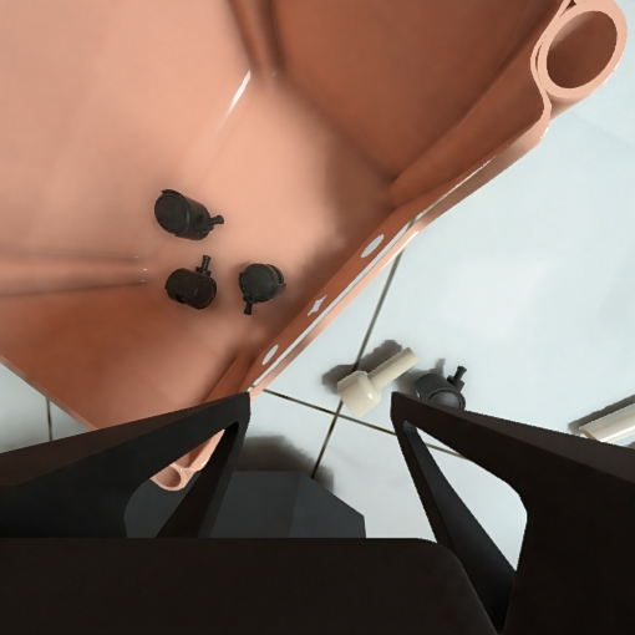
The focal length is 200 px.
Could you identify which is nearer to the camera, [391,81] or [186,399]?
[391,81]

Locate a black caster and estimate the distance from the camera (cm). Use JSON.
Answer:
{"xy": [186, 279], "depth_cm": 18.8}

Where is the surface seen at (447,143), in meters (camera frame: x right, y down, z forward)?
(0.073, -0.099, 0.110)

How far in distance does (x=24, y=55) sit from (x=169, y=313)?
17.9 centimetres

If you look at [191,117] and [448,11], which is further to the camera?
[191,117]

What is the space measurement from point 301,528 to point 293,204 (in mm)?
295

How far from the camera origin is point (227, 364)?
228 mm

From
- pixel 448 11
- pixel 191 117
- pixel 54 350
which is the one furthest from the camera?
pixel 191 117

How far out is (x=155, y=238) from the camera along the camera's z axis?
0.697 feet

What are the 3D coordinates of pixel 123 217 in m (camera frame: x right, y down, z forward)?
(-0.182, -0.095, 0.182)

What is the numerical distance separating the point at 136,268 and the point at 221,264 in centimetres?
9.2

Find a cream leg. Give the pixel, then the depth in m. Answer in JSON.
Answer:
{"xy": [354, 396], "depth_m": 0.195}

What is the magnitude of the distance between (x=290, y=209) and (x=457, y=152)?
0.14m

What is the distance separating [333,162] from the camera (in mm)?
181

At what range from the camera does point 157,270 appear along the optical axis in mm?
224

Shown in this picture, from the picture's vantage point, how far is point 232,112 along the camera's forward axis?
0.583ft

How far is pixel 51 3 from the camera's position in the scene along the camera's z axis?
94 mm

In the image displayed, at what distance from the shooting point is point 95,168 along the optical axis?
0.15 m

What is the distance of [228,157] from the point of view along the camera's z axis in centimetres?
18.9
